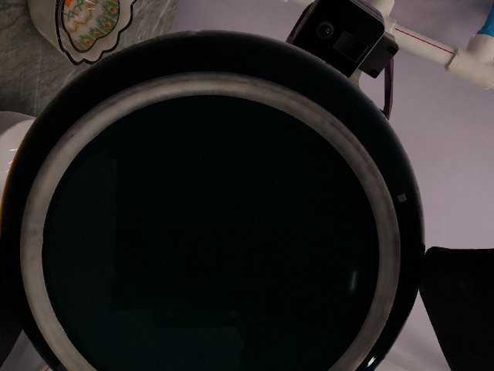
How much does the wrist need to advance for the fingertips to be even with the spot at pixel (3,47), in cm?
It's 35.9 cm.
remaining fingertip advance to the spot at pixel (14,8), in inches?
14.5 in ahead.
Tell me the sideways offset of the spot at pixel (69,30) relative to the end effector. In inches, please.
Maybe 7.1 in left.
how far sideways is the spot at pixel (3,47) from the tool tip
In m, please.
That's 0.227 m left.
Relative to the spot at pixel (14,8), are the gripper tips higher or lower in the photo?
The gripper tips are lower in the photo.
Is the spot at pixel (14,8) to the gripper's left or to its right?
left
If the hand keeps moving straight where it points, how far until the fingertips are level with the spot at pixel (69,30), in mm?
408 mm ahead.
